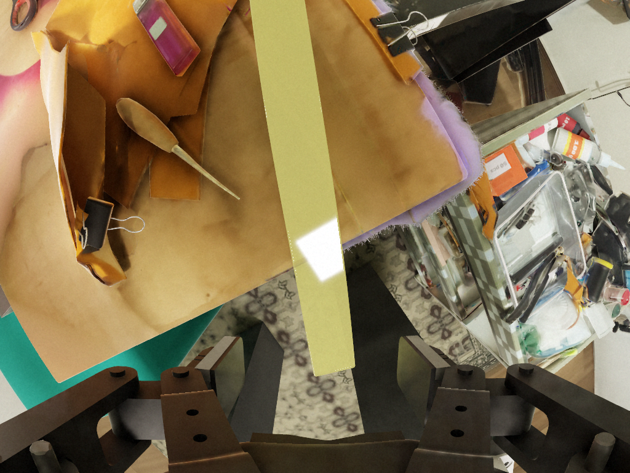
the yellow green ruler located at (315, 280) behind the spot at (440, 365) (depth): 13.6 cm
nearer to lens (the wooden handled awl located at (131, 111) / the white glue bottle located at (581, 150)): the wooden handled awl
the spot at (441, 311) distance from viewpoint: 107.7 cm
